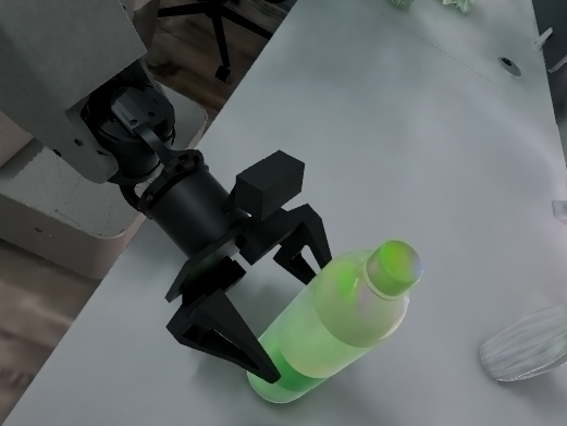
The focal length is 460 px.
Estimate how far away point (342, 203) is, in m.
0.575
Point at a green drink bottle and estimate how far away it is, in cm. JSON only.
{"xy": [347, 306], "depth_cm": 27.5}
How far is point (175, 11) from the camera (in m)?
1.699
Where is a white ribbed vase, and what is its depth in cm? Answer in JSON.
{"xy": [521, 350], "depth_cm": 47.4}
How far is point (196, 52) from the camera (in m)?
1.768
